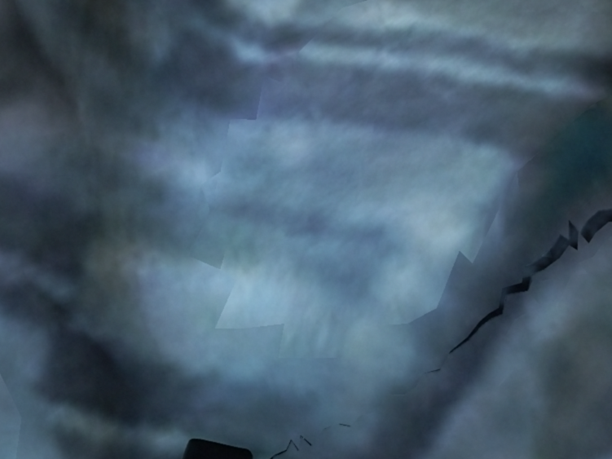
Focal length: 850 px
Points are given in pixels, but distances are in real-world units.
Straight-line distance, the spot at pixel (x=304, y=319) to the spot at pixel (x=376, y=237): 11 millimetres.
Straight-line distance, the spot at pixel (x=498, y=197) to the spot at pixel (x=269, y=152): 29 millimetres.
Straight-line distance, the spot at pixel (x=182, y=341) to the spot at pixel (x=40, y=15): 38 millimetres.
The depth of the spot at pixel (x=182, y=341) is 92 millimetres.
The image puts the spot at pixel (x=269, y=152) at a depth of 100 millimetres.
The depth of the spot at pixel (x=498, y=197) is 82 millimetres.
